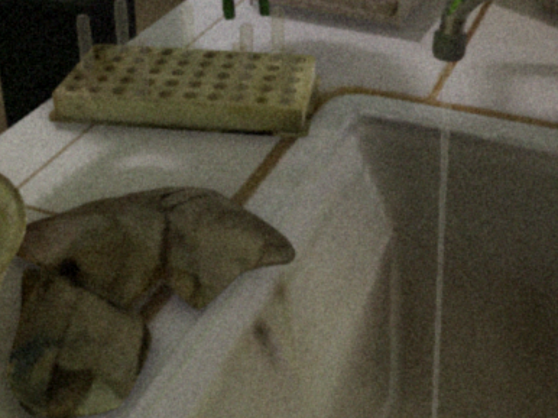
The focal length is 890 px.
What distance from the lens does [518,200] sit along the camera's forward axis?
2.515 ft

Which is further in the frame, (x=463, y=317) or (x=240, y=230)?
(x=463, y=317)

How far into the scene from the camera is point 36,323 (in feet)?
1.729

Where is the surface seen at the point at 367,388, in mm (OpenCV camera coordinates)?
(81, 164, 837)

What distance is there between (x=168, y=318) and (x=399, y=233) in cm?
31.0

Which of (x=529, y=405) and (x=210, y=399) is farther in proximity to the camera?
(x=529, y=405)

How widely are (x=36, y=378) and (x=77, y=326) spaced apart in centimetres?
3.9

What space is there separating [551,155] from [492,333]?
17.0 cm

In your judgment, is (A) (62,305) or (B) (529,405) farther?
(B) (529,405)

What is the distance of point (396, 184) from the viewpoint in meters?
0.802

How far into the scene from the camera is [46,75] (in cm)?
114.7

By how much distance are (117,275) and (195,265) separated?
5.0 cm

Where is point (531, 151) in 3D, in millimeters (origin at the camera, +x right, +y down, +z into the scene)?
(210, -48, 751)

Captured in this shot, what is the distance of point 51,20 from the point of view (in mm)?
1097

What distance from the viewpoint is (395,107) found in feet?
2.622

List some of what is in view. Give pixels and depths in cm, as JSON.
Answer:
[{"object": "cloth towel", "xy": [67, 334], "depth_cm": 51.6}]

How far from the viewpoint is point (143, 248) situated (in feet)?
1.880

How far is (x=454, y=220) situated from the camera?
31.18 inches
